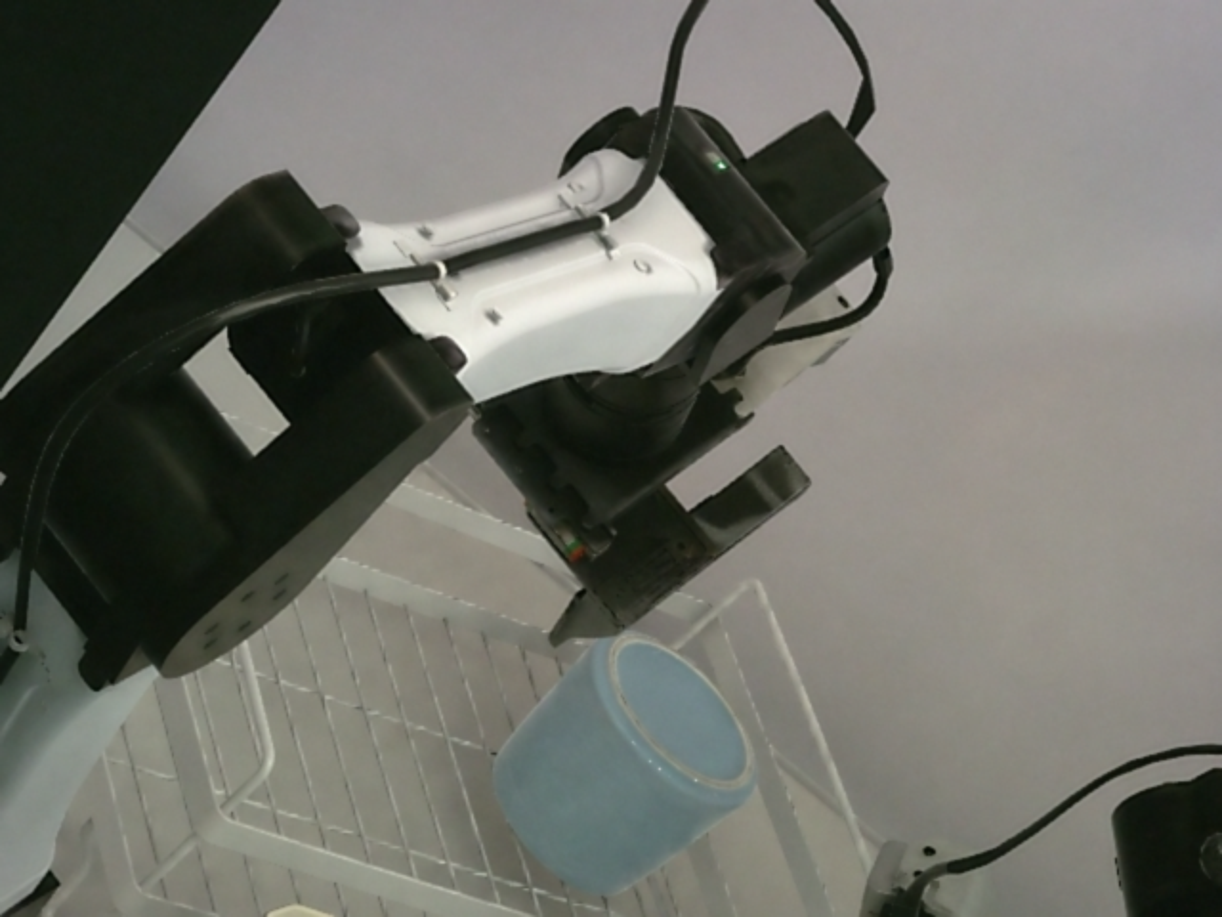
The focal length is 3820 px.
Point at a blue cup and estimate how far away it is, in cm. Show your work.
Pixel: (610, 807)
Endpoints: (534, 856), (710, 680)
Size in pixels = √((710 − 534)² + (856 − 680)²) = 249 px
Real size ≈ 12.4 cm
Distance from the camera = focal length × real size / size in pixels = 3820 × 12.4 / 249 = 190.2 cm
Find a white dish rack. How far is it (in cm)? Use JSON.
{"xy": [233, 837], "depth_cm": 153.9}
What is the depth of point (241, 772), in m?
1.77
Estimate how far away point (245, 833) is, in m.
1.54
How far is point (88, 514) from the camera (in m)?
1.12
